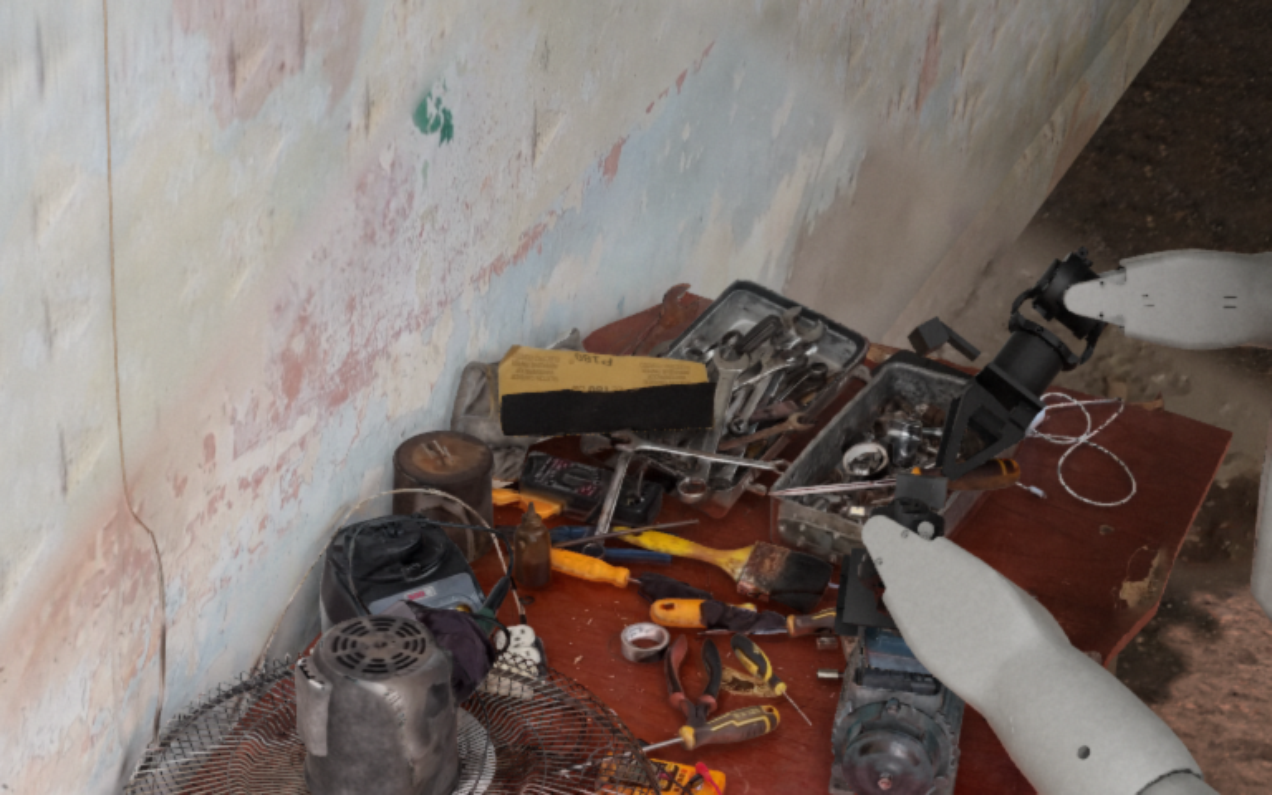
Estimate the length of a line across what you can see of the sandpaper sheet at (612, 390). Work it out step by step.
Real size: about 22.1 cm
Endpoints: (498, 390), (715, 390)
Size in the image = 715 - 498 = 217 px
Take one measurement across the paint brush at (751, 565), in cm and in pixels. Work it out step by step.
Real size: about 18.6 cm
Endpoints: (648, 531), (826, 590)
Size in the image = sqrt((826 - 648)^2 + (590 - 531)^2) = 188 px
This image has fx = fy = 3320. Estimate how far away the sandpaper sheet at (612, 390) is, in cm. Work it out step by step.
Distance from the camera = focal length * real size / size in the image = 3320 * 22.1 / 217 = 338.1 cm
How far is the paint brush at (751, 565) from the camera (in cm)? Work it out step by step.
Distance from the camera = focal length * real size / size in the image = 3320 * 18.6 / 188 = 328.5 cm
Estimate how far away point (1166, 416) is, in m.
3.478
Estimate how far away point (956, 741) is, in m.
2.850
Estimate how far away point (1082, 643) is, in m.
3.116
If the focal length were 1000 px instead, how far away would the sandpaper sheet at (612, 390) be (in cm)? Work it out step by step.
Distance from the camera = focal length * real size / size in the image = 1000 * 22.1 / 217 = 101.8 cm
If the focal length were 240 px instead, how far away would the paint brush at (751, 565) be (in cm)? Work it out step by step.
Distance from the camera = focal length * real size / size in the image = 240 * 18.6 / 188 = 23.7 cm
